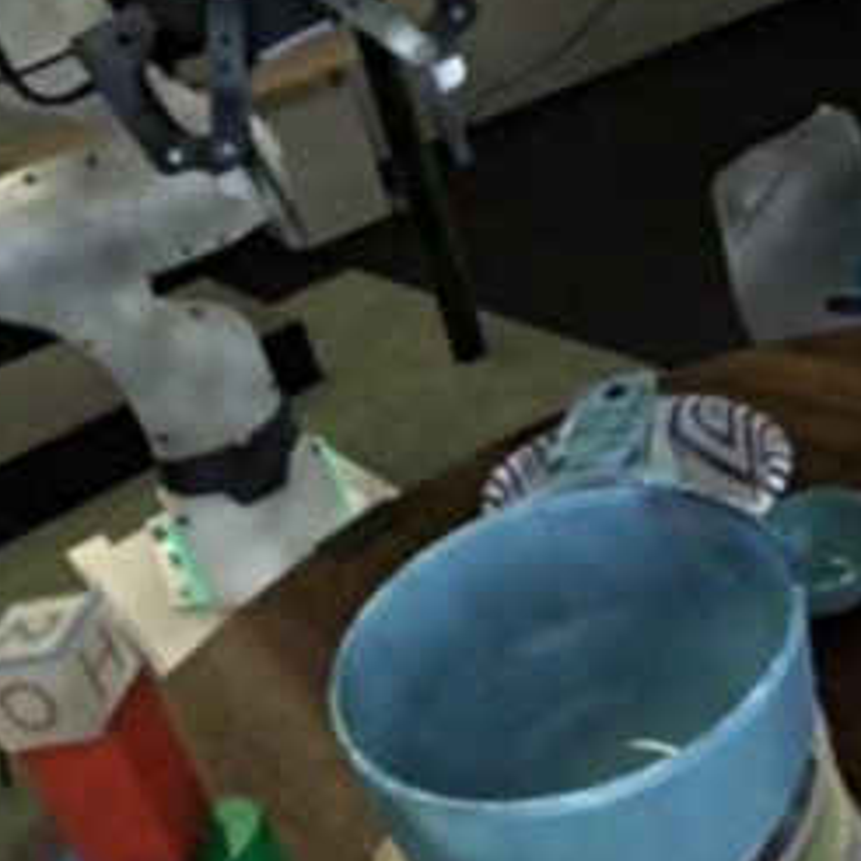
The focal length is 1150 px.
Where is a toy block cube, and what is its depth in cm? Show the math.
Pixel: (64, 691)
Opposite edges: (17, 605), (83, 737)
Span in the image = √((83 − 17)² + (737 − 605)²) = 148 px
Physical span ≈ 4.5 cm
Depth = focal length × physical span ÷ span in the image = 1150 × 4.5 ÷ 148 = 35.0 cm
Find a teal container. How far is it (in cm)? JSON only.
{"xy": [586, 631], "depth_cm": 26.6}
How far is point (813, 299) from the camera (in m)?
2.019
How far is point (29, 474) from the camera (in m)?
1.269
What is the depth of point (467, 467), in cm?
66.6
